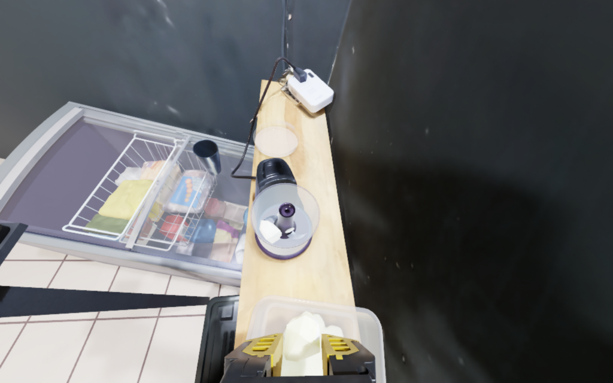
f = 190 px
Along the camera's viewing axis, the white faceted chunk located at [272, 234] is 293 millimeters out.
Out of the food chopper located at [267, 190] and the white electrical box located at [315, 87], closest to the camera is the food chopper.
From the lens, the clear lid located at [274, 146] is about 459 millimeters away.
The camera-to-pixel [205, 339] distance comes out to 848 millimeters.
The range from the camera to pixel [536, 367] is 111 millimeters.
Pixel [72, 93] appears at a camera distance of 785 millimeters.
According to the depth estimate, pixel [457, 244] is 162 millimeters from the camera.
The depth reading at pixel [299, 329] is 150 millimeters.
